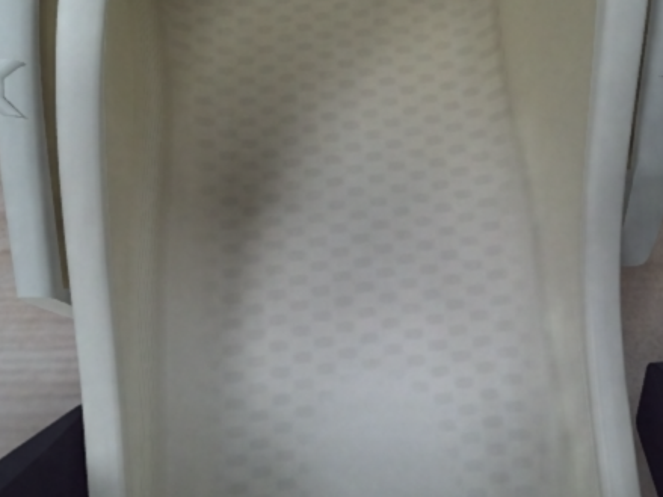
Question: Fingertips to the spot at pixel <342, 236>: how far?
Answer: About 3.1cm

Question: Gripper aimed at the spot at pixel <558, 49>, within 4cm? Return a boolean.
Answer: False

Question: how far do the fingers have to go forward to get to the spot at pixel <558, 49>
Answer: About 1.0cm

